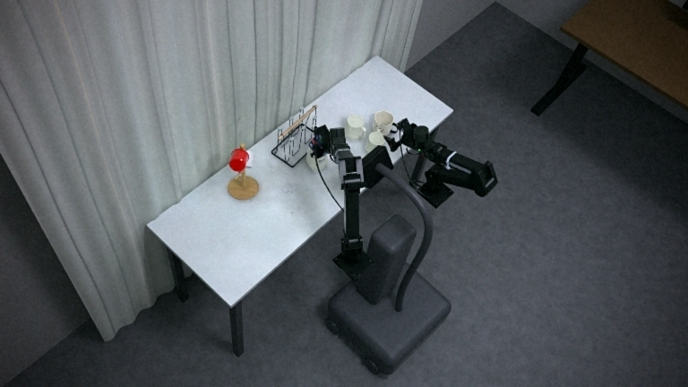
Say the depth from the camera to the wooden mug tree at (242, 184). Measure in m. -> 2.80
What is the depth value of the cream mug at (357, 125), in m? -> 2.98
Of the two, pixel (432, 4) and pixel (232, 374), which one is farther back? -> pixel (432, 4)
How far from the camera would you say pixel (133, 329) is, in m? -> 3.18
